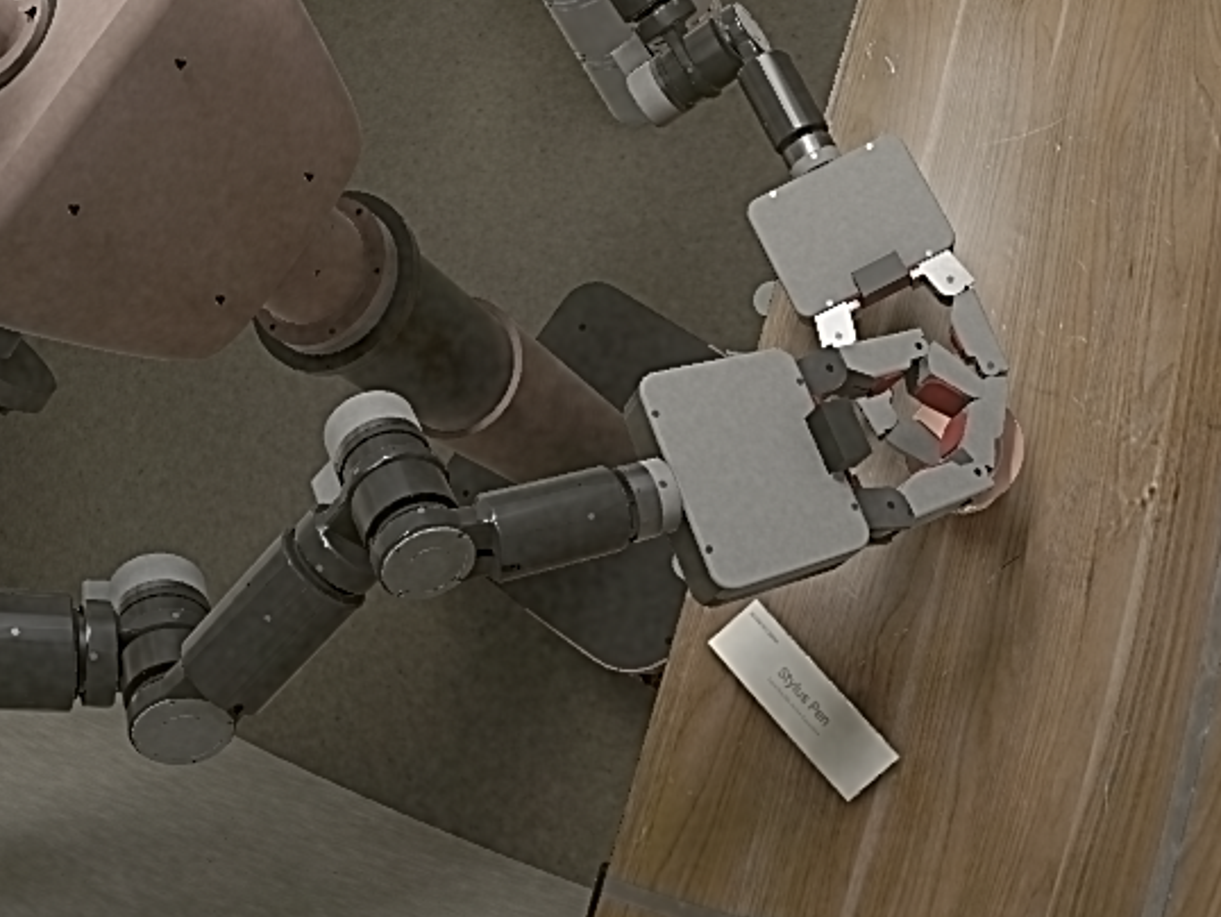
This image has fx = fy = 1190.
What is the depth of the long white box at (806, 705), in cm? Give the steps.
Real size ≈ 18.8 cm
Opposite edges: (731, 622), (873, 779)
Apparent size = √((873 - 731)² + (779 - 622)²) = 212 px
Depth = focal length × real size / apparent size = 1190 × 18.8 / 212 = 105.5 cm
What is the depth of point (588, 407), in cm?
141.4
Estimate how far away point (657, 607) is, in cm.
169.6
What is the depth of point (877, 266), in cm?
93.6
